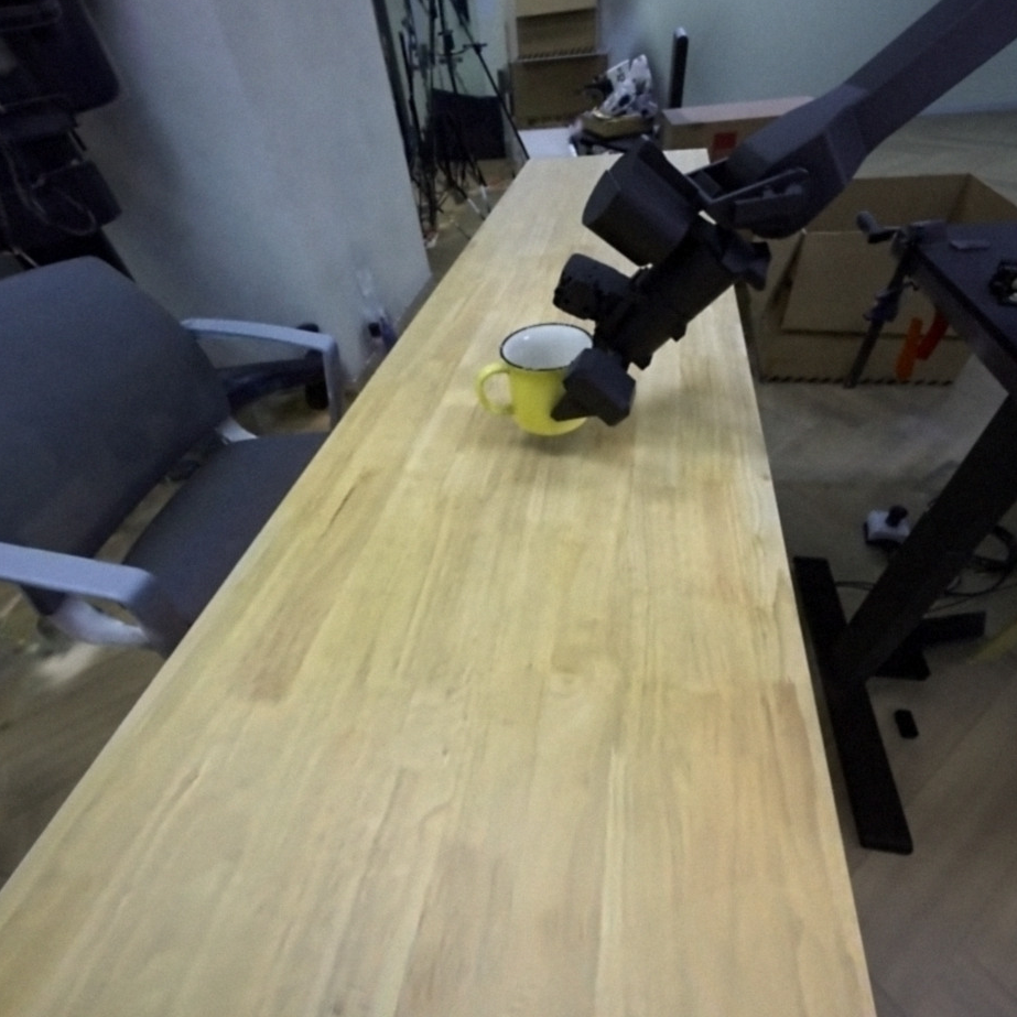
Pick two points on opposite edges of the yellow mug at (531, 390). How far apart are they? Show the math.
Physical size ≈ 11.5 cm
Edges: (527, 430), (539, 324)
Size in pixels = √((539 - 527)² + (430 - 324)²) = 107 px
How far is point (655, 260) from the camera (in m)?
0.383
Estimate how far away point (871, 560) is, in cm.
125.2
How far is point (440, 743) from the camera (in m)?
0.360
